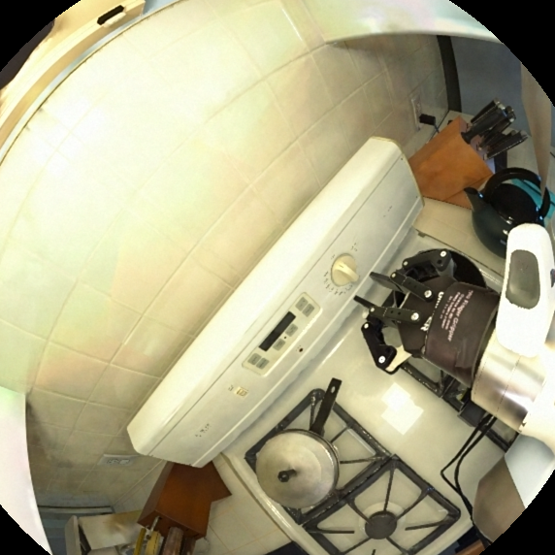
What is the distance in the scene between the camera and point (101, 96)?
14.2cm

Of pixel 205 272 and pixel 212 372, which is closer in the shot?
pixel 212 372

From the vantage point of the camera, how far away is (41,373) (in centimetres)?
20.4

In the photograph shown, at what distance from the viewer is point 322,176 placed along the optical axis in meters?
0.40

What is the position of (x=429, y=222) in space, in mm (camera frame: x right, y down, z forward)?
(395, -145, 516)

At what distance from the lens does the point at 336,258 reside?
0.35 meters

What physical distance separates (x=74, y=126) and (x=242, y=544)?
843mm

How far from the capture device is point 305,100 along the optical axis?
0.30 metres

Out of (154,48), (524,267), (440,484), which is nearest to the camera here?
(524,267)

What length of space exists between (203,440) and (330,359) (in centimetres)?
31.7

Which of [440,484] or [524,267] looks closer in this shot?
[524,267]

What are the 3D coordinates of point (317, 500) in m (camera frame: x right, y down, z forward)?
(0.074, 0.366, 0.261)

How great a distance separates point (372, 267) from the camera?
0.40m

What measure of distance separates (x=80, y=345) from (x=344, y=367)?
496mm

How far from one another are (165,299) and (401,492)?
1.924 feet

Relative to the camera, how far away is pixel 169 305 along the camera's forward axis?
32.4cm

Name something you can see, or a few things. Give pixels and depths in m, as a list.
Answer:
- oven dial [344,267]: 0.342 m
- burner grate [425,487]: 0.252 m
- silver pot lid [303,455]: 0.317 m

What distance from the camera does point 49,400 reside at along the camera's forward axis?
0.731 ft
